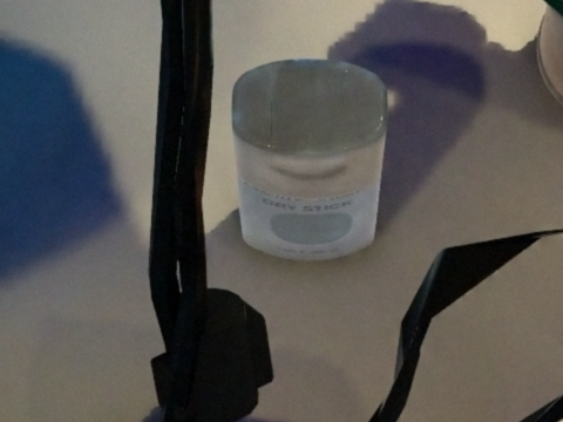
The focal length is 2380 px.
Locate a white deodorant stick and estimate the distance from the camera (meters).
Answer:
(346,216), 0.747 meters

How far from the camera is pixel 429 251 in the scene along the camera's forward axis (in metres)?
0.796

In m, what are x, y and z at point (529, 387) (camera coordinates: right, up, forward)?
(0.082, -0.058, 0.782)

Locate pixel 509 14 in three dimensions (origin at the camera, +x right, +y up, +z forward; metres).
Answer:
(0.079, 0.068, 0.819)

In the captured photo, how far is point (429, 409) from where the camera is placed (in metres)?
0.780

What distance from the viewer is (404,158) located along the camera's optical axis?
80.5 cm

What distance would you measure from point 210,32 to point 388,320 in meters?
0.431

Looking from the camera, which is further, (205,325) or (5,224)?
(5,224)

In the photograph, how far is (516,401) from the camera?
78.1 cm

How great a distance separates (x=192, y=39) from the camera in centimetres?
36.3

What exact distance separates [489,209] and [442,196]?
16 mm

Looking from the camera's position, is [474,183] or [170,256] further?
[474,183]

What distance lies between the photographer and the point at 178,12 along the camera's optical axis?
377mm

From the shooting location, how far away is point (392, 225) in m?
0.798

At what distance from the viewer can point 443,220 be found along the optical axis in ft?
2.620

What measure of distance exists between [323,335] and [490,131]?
3.59 inches

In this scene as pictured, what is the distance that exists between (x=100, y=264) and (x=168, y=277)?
0.403 meters
